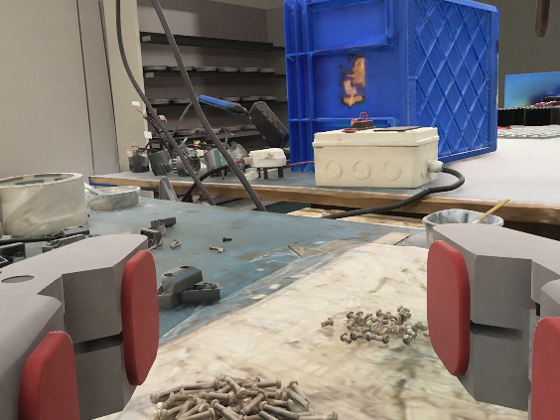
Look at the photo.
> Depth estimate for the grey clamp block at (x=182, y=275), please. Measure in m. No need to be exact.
~0.33 m
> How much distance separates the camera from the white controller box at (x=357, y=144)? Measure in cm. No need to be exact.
~78 cm
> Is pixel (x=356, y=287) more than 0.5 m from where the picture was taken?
nope
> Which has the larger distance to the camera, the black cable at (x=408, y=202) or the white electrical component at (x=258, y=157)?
the white electrical component
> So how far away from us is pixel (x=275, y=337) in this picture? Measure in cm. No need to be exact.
~27 cm
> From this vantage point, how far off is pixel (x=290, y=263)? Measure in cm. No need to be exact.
~41 cm
